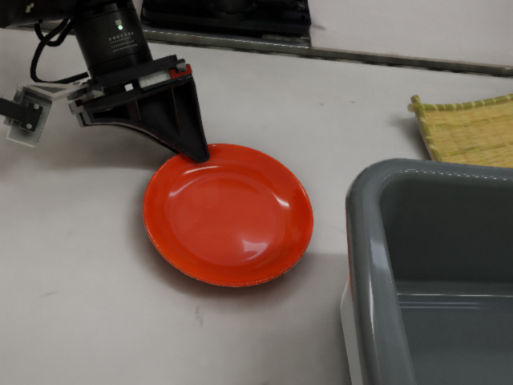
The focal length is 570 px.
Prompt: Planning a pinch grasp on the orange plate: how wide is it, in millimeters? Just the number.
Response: 153

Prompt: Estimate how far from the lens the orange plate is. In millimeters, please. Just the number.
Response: 529

